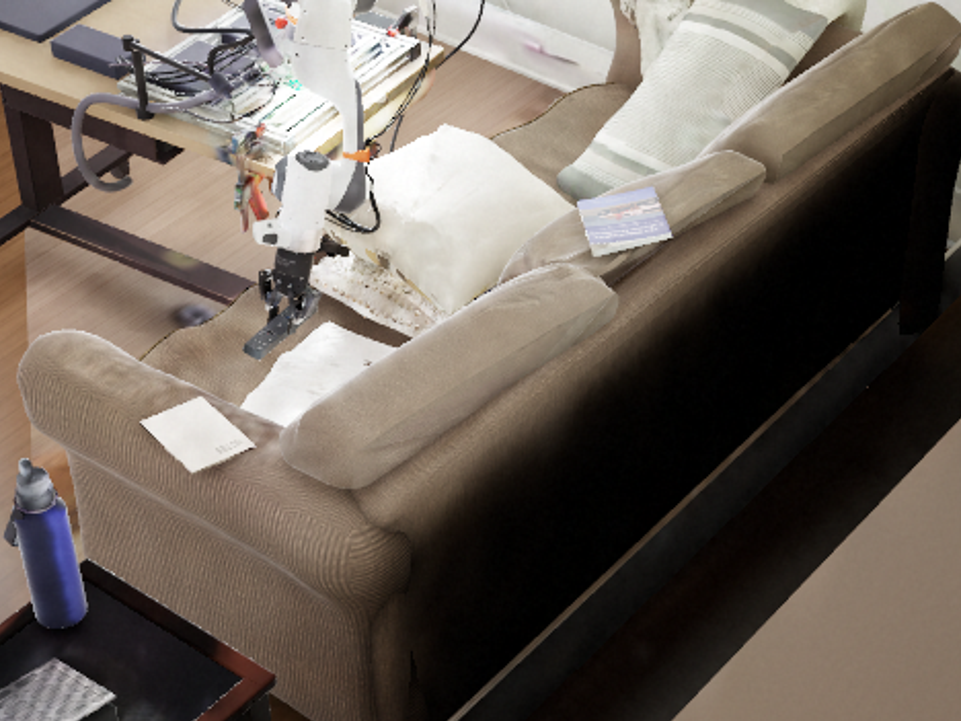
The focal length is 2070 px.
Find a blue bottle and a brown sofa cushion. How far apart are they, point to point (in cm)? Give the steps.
Blue bottle: pixel (42, 508), depth: about 324.9 cm
Brown sofa cushion: pixel (875, 70), depth: about 434.5 cm
Difference across the image: about 173.6 cm
Depth difference = 434.5 - 324.9 = 109.6 cm
Distance = sqrt(difference across the image^2 + depth difference^2) = sqrt(173.6^2 + 109.6^2) = 205.3 cm
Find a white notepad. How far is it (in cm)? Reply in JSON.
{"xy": [206, 448], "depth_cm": 363.4}
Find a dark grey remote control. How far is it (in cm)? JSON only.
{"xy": [257, 344], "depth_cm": 402.2}
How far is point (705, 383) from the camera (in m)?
4.235
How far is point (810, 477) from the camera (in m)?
4.653
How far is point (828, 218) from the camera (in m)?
4.376
